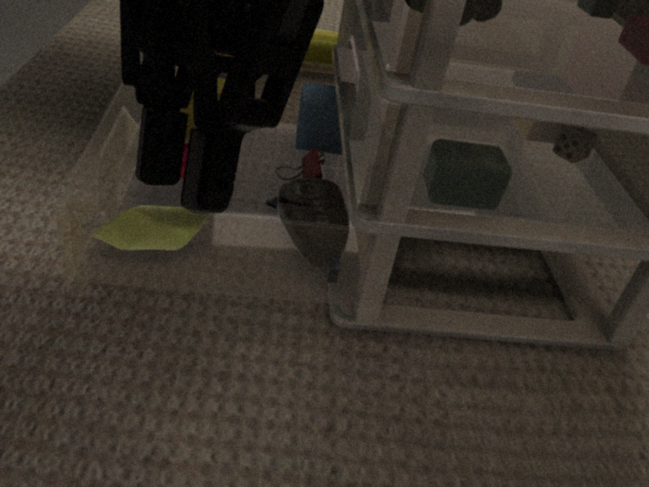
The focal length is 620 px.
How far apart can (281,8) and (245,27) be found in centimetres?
1.7

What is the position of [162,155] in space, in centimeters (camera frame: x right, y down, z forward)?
(-8.2, -4.4, 31.6)

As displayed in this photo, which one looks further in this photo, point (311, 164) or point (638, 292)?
point (311, 164)

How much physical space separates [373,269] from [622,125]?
11.8 cm

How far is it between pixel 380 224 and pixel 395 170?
0.089 ft

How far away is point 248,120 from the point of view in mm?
255

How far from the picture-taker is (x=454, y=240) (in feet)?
0.908

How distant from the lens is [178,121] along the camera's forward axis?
315mm

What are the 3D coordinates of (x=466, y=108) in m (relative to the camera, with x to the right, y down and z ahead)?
(0.054, -0.051, 0.238)

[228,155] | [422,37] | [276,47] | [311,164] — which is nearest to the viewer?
[422,37]

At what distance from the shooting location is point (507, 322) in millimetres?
324

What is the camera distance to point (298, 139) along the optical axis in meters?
0.428

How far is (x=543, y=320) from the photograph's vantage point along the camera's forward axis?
0.329 meters

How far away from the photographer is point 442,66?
228 millimetres

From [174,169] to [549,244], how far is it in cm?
18.8

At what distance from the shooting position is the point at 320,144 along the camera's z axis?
431 millimetres

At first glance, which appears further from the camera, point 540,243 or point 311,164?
point 311,164

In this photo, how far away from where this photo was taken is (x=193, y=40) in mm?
258

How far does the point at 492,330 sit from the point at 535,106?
0.125m

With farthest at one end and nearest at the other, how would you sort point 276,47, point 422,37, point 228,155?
point 228,155 > point 276,47 > point 422,37

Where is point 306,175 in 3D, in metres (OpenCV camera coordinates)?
(-0.012, -0.043, 0.395)

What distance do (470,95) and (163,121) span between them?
154 millimetres

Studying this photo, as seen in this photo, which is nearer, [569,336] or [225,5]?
[225,5]
